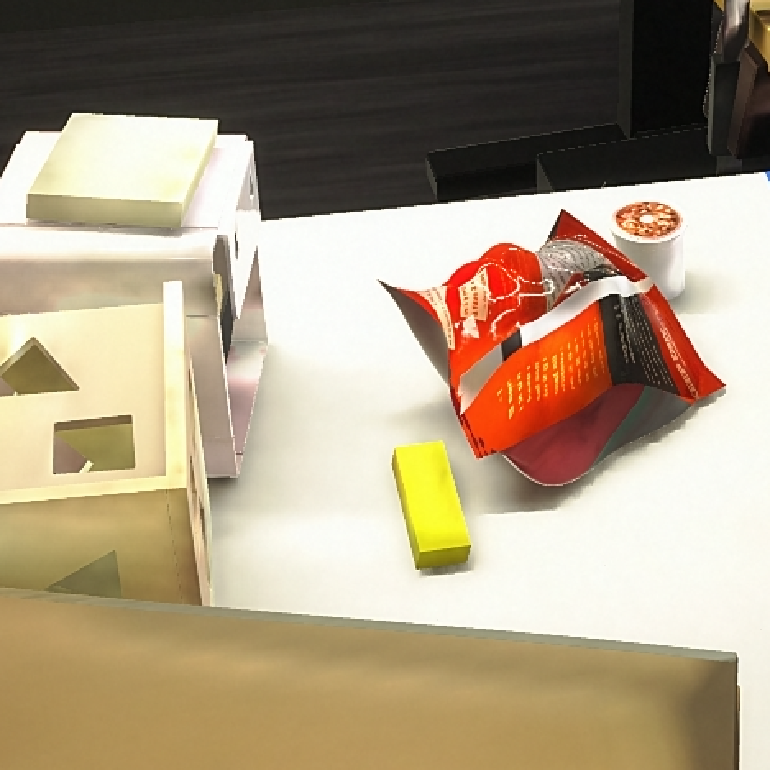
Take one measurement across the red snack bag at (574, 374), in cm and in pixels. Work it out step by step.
Actual size ≈ 12.1 cm
Edges: (500, 243), (617, 449)
Apparent size = √((617 - 500)² + (449 - 243)²) = 237 px
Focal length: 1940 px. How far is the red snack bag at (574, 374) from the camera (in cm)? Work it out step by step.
Depth = focal length × actual size / apparent size = 1940 × 12.1 / 237 = 99.0 cm
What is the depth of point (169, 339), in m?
0.837
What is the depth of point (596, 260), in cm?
101.6
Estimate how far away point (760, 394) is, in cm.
102.6
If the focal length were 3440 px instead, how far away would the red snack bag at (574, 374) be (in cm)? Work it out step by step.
Depth = focal length × actual size / apparent size = 3440 × 12.1 / 237 = 175.6 cm
